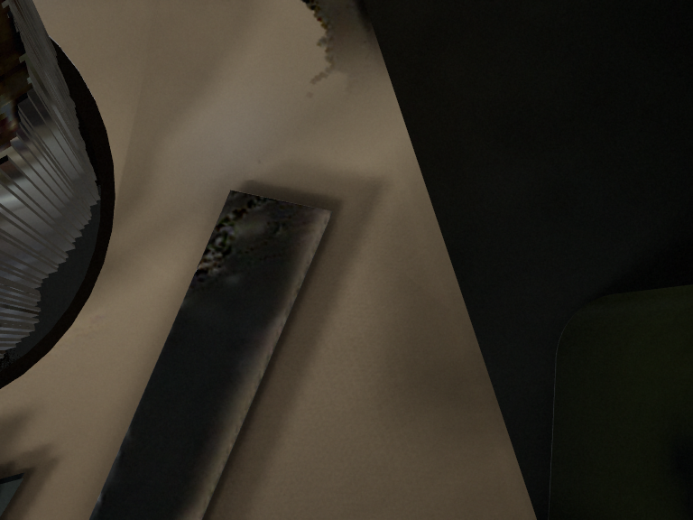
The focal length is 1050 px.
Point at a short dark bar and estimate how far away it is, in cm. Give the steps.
Location: (202, 403)
Edges: (164, 345), (258, 386)
Apparent size = √((258 - 164)² + (386 - 345)²) = 103 px
Actual size ≈ 2.4 cm
Depth = focal length · actual size / apparent size = 1050 · 2.4 / 103 = 24.5 cm
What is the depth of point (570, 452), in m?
0.71
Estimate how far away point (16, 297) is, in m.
0.25
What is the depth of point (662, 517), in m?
0.57
